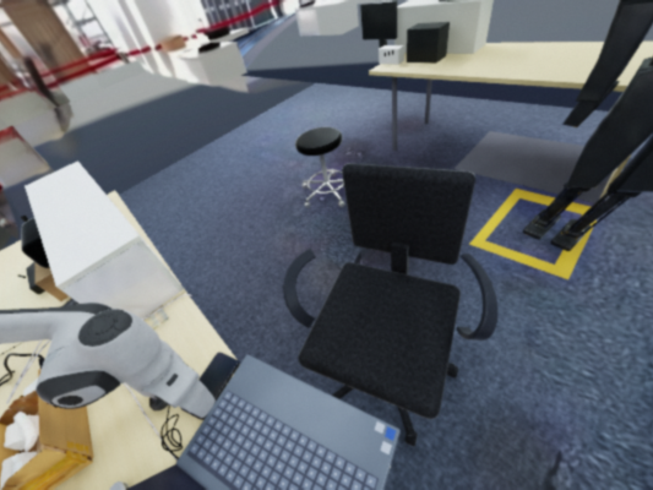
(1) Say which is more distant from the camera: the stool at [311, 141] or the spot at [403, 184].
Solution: the stool at [311, 141]
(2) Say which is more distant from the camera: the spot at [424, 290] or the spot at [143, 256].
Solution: the spot at [424, 290]
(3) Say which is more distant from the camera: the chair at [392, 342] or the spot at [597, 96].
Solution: the spot at [597, 96]
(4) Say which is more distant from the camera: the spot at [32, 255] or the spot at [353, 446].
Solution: the spot at [32, 255]
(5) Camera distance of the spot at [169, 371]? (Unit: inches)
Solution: 20.9 in
